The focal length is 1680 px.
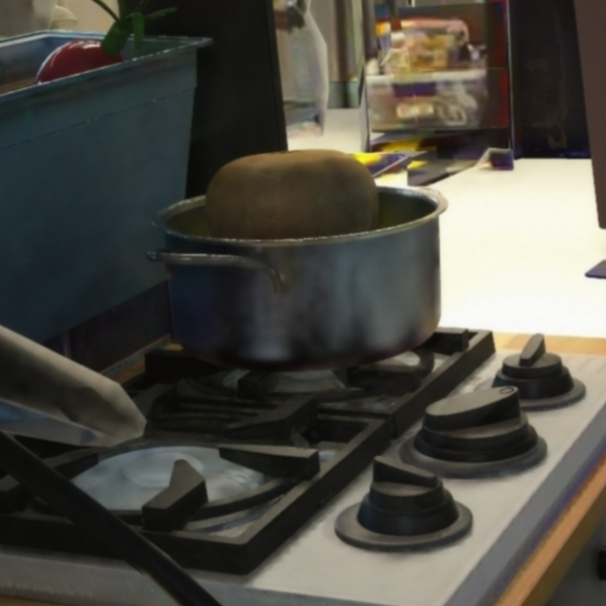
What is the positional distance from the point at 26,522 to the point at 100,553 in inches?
1.26

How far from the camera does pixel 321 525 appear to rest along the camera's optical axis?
2.023ft

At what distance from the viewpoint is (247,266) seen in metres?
0.70

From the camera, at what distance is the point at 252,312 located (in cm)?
71.4

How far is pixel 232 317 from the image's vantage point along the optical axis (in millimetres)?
719

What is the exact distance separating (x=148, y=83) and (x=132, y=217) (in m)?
0.07

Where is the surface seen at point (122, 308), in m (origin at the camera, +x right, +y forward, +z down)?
(-0.094, 0.873, 0.003)

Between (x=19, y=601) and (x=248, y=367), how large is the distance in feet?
0.55

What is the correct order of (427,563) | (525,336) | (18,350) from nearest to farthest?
(18,350)
(427,563)
(525,336)

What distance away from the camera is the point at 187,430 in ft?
2.37

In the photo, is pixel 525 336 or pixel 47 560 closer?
pixel 47 560

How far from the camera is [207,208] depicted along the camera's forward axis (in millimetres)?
754

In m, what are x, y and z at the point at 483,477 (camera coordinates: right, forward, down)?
(0.070, 0.652, 0.068)

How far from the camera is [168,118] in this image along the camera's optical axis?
824mm

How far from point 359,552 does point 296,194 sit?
189mm

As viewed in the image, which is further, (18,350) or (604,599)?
(604,599)

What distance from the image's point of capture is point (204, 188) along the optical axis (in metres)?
0.89

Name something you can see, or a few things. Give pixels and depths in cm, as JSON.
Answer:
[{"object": "toy", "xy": [83, 57], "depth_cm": 80.1}, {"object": "silver metal pot", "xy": [360, 289], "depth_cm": 71.3}, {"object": "stove knob", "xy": [497, 436], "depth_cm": 65.7}]
